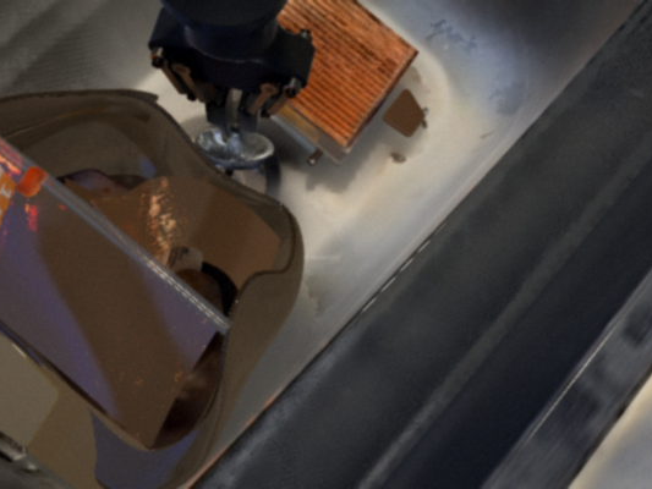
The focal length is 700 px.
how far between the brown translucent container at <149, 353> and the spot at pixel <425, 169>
10.7 inches.
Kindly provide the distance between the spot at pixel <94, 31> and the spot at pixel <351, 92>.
7.7 inches.
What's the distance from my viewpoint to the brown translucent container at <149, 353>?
14.9 inches.
